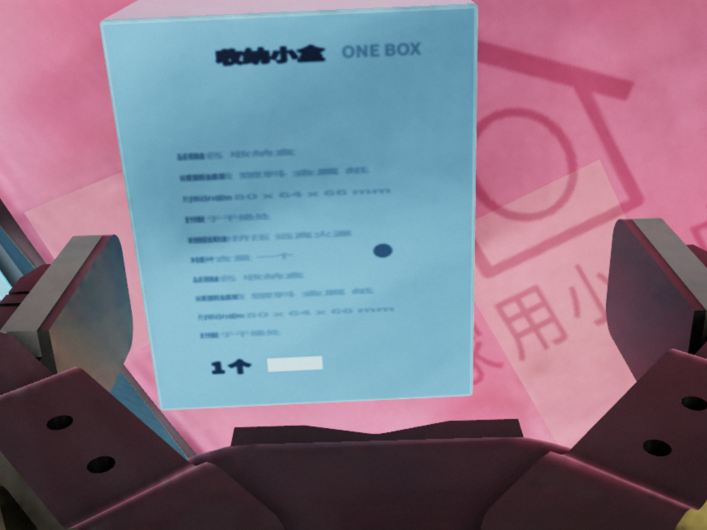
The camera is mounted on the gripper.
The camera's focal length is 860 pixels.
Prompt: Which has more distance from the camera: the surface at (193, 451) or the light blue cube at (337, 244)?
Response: The surface at (193, 451).

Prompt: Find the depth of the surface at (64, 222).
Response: 25.4cm.

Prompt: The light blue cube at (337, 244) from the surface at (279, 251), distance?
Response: 1.2cm.

